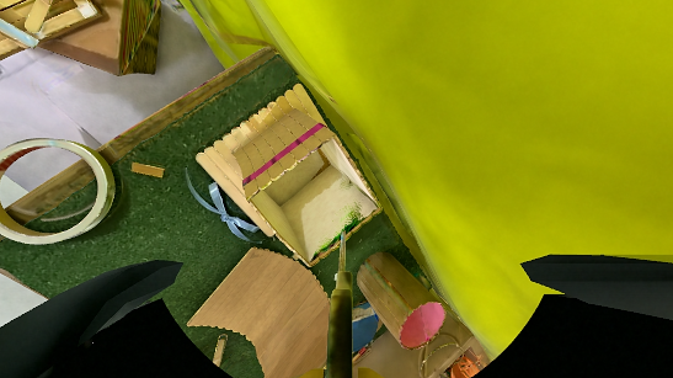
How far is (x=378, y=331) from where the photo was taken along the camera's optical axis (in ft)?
1.52

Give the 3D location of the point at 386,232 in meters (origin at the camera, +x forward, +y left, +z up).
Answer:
(0.406, -0.071, -0.059)

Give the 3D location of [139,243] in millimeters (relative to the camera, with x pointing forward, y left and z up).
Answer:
(301, 192, -52)

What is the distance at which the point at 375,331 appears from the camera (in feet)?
1.49

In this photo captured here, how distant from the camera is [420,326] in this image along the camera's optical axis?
0.36m

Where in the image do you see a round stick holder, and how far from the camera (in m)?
[399,302], 0.331 m

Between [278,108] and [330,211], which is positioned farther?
[278,108]

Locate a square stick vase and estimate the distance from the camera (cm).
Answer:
(300, 196), 32.2 cm

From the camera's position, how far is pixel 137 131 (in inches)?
10.85

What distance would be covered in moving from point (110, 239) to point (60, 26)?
0.20 m

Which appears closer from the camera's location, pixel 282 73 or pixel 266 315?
pixel 282 73

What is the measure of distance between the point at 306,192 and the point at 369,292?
0.16m

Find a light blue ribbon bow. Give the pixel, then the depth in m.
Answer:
(235, 221), 0.320 m

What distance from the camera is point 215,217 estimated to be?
0.32 m

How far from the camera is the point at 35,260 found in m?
0.28

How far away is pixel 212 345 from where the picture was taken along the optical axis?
14.47 inches

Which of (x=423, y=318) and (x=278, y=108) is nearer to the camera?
(x=278, y=108)

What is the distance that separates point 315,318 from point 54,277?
246 millimetres

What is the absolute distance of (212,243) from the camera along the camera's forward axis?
1.070 ft

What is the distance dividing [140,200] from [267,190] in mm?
115
